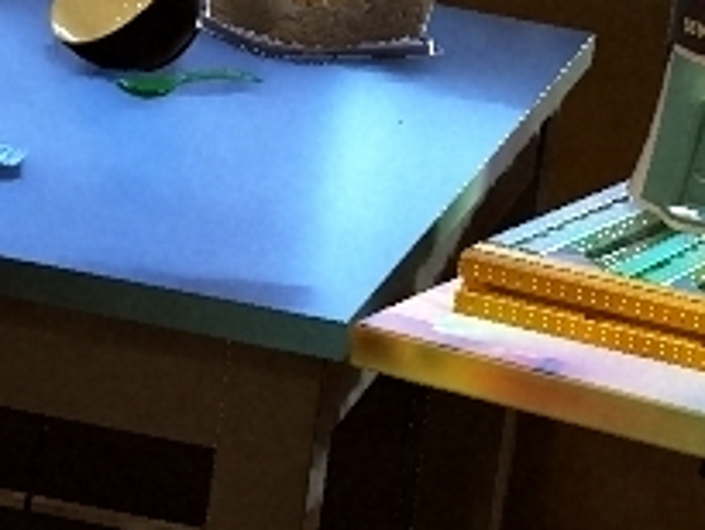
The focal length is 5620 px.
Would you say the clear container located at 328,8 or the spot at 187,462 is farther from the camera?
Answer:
the spot at 187,462
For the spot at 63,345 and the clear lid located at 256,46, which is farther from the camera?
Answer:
the clear lid located at 256,46
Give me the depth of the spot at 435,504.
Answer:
approx. 4.30 metres
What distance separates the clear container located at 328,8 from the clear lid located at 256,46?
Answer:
approx. 0.06 metres
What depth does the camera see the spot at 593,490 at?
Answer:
approx. 4.98 metres
